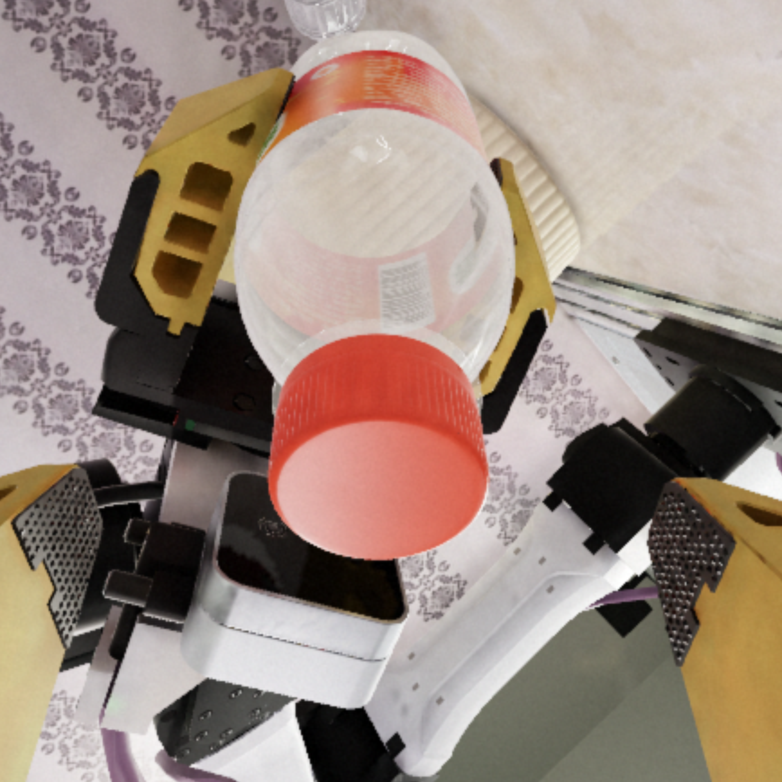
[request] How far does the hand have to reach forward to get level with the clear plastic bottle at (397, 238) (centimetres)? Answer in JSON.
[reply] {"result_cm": 2.8}
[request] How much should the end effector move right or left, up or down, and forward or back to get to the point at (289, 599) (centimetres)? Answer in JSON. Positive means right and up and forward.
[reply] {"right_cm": -1.6, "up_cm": -4.2, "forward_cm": 1.3}
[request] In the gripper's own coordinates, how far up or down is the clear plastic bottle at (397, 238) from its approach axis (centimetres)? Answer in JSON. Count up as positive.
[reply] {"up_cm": 2.7}
